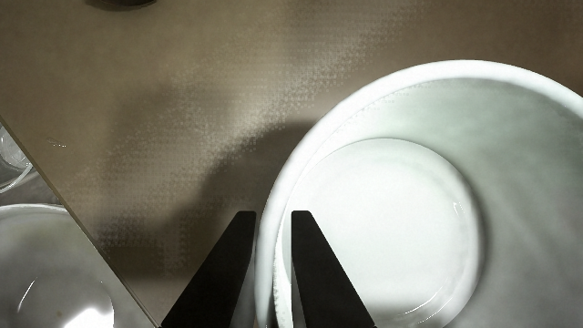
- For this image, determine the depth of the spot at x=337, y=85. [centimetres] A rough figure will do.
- I'd estimate 21 cm.
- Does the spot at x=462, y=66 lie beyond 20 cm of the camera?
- No
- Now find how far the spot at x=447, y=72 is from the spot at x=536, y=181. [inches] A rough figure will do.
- 2 in or so.
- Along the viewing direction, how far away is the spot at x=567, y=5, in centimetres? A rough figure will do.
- Around 22 cm.
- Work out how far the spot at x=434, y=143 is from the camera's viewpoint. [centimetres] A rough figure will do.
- 16 cm, roughly.
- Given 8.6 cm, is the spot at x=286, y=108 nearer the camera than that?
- No
